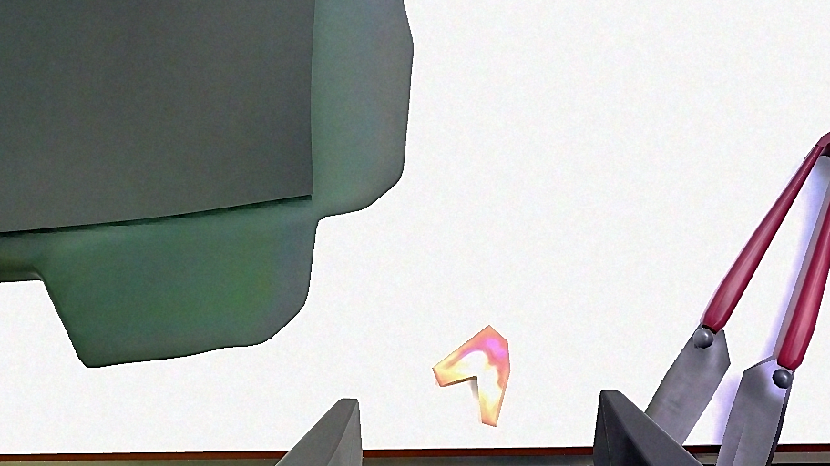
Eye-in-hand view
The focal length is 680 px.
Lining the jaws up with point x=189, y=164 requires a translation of 3 in to the left and 0 in up.
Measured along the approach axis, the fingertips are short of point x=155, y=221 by 3 in.
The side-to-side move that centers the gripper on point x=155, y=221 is 3 in to the left.
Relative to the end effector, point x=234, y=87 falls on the left.
